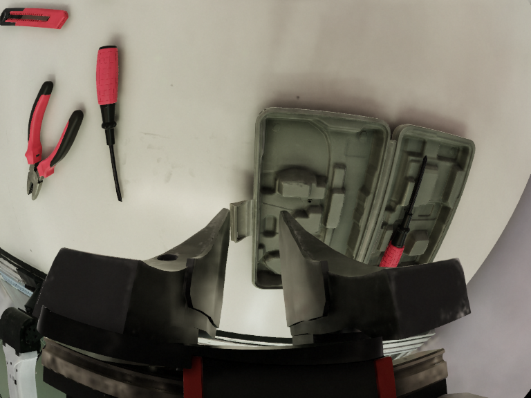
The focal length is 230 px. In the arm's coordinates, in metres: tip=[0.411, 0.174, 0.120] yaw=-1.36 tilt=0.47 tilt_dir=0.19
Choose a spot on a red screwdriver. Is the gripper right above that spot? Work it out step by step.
Red screwdriver: pixel (106, 95)
Where the gripper would land: (256, 170)
Offset right in the picture ≈ -0.137 m
Offset up in the picture ≈ 0.072 m
Picture right, in the arm's axes = (cos(yaw), sin(yaw)) = (cos(-1.36), sin(-1.36)) = (0.209, -0.978)
Picture up, in the arm's axes = (-sin(yaw), cos(yaw)) = (0.978, 0.209)
Move = offset right × picture right + offset up × picture up = -0.137 × (0.209, -0.978) + 0.072 × (0.978, 0.209) = (0.042, 0.149) m
Target = tip + move = (0.411, 0.174) + (0.042, 0.149) = (0.453, 0.323) m
Length of the move = √(0.042² + 0.149²) = 0.155 m
Lined up (within 0.02 m)? 0.155 ≥ 0.02, so no
